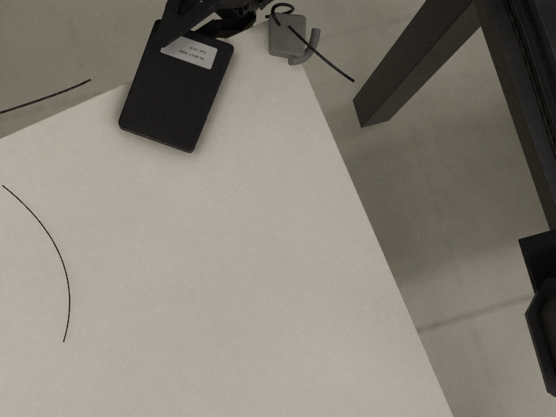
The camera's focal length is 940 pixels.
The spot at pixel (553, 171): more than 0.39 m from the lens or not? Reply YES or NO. YES.
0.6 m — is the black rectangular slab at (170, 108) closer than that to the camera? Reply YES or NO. NO.
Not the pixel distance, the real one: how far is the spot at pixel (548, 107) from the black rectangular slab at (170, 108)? roughly 0.314 m
